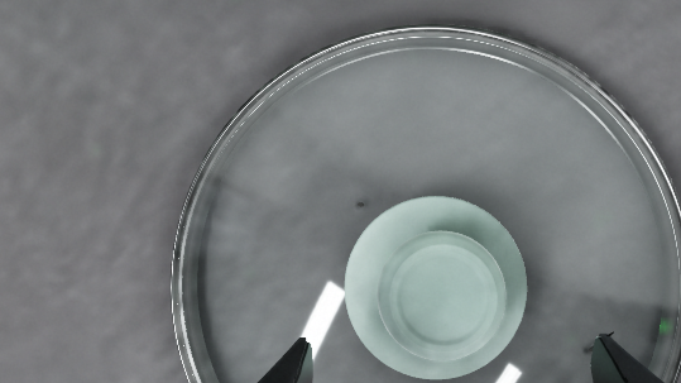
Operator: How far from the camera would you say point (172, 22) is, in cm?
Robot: 19.9
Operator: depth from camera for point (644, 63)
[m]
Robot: 0.184
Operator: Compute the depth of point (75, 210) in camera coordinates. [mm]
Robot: 198
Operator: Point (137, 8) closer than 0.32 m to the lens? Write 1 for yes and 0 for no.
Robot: 1
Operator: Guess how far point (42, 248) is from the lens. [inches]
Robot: 7.8
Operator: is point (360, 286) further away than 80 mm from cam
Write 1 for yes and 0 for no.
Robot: 1
